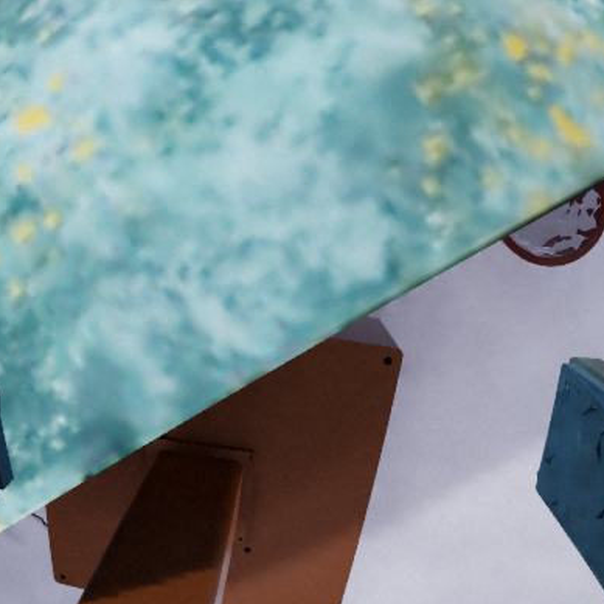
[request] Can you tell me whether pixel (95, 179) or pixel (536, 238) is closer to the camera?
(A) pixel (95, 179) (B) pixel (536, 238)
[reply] (A)
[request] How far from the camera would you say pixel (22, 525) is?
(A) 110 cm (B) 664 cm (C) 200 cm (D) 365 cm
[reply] (A)
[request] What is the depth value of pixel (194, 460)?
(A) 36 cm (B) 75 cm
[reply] (B)
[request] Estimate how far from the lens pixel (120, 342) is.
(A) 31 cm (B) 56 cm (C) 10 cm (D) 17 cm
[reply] (D)
